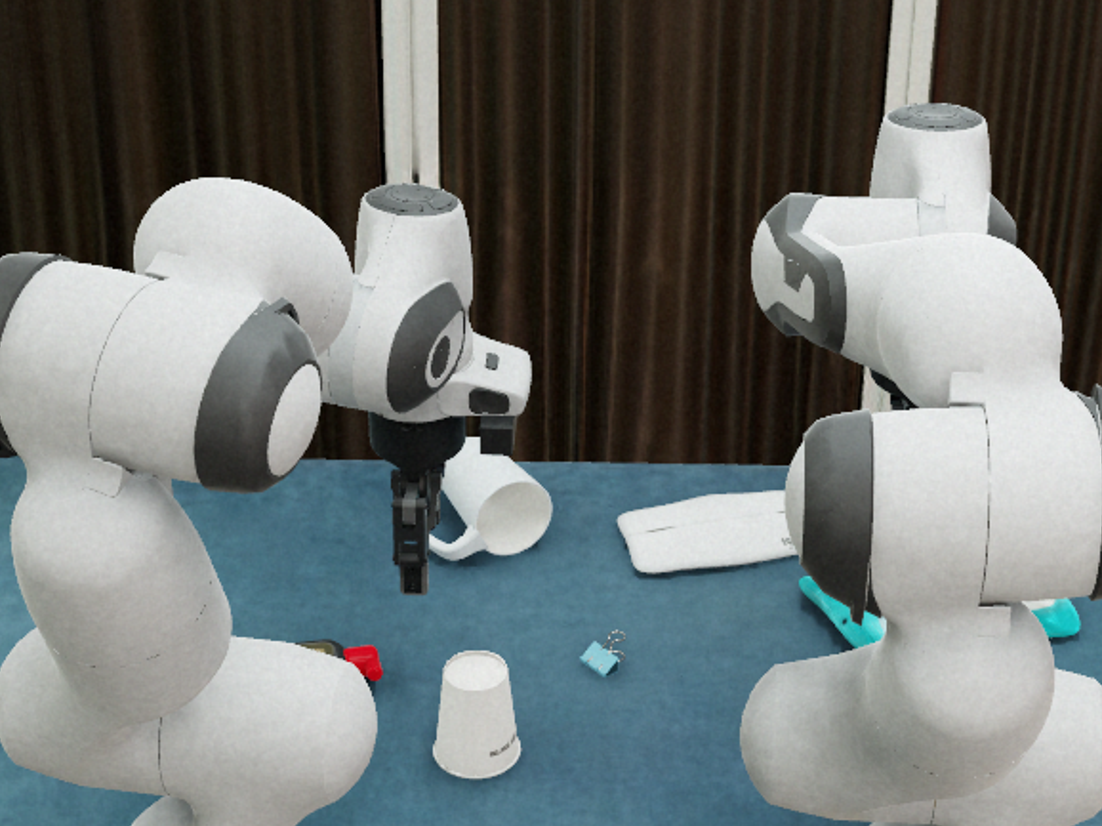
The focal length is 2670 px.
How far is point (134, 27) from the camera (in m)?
2.857
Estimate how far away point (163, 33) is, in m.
2.852
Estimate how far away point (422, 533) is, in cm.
205.7
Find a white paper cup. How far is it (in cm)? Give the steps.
Pixel: (469, 712)
Opposite edges: (476, 650), (476, 778)
Apparent size = 778 - 650 = 128 px
True size ≈ 10.7 cm
Distance = focal length × true size / apparent size = 2670 × 10.7 / 128 = 223.2 cm
